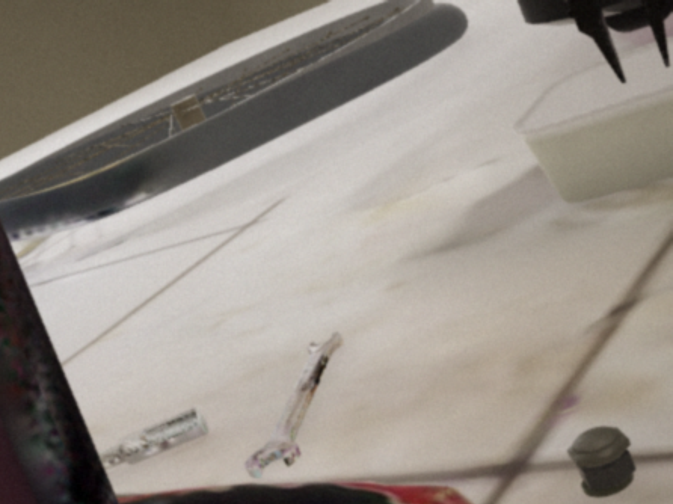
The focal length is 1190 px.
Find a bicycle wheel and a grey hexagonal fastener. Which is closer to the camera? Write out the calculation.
Bicycle wheel: at (307, 76), depth ≈ 127.8 cm
Grey hexagonal fastener: at (607, 447), depth ≈ 35.4 cm
Compare the depths: 35.4 < 127.8
Closer to the camera: grey hexagonal fastener
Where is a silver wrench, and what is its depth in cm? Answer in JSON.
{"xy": [301, 394], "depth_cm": 54.4}
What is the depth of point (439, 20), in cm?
143.6
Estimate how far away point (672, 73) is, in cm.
70.4
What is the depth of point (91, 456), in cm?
28.5
